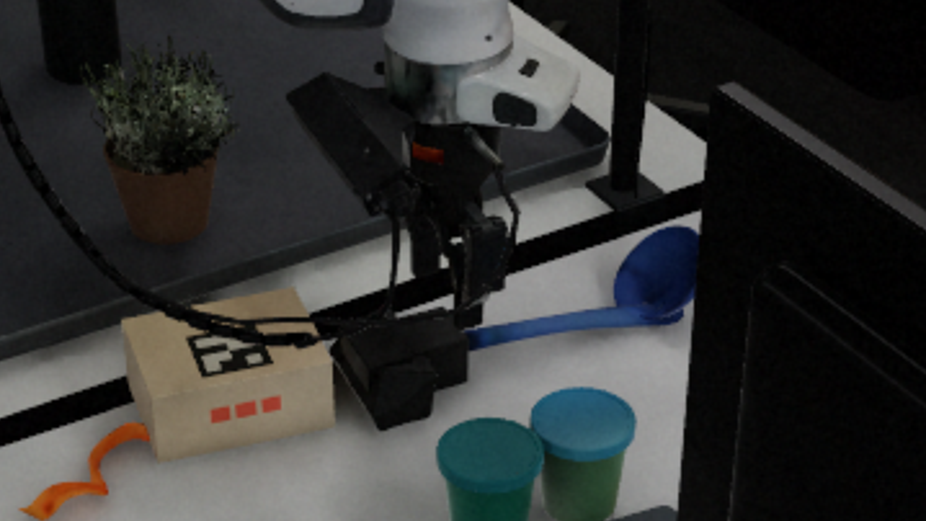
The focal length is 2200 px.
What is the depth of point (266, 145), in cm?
194.7
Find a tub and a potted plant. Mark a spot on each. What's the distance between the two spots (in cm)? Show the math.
Tub: pixel (563, 481), depth ≈ 151.3 cm
Potted plant: pixel (179, 171), depth ≈ 176.9 cm
Gap across the image ≈ 37.4 cm
Depth gap = 176.9 - 151.3 = 25.6 cm
Straight-line distance = √(gap across the image² + depth gap²) = √(37.4² + 25.6²) = 45.3 cm
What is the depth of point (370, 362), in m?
1.622
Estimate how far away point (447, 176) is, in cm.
153.2
